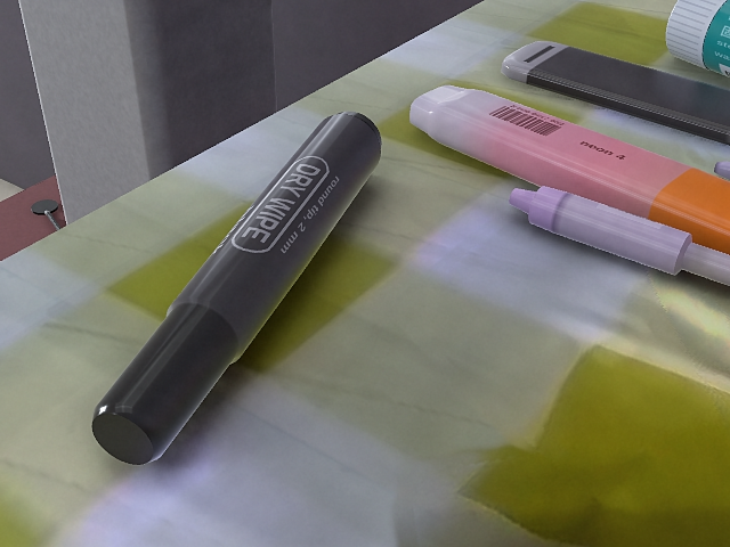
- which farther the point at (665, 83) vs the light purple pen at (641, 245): point at (665, 83)
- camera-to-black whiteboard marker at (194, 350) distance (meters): 0.18
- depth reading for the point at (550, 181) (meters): 0.26
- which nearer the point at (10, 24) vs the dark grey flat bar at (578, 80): dark grey flat bar at (578, 80)
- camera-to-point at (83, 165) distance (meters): 0.71
